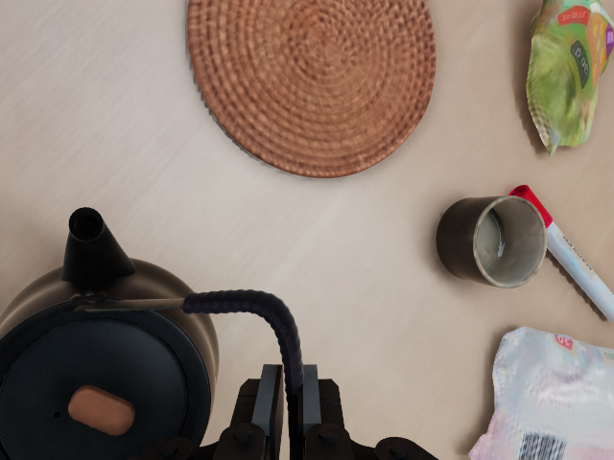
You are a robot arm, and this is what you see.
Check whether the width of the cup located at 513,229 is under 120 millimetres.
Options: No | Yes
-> Yes
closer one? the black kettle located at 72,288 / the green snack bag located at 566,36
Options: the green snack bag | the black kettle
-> the black kettle
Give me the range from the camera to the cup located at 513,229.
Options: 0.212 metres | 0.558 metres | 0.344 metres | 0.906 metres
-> 0.344 metres
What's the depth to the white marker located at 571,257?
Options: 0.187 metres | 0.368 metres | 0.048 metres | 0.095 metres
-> 0.368 metres
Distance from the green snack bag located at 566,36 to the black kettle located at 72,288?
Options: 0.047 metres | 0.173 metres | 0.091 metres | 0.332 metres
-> 0.332 metres
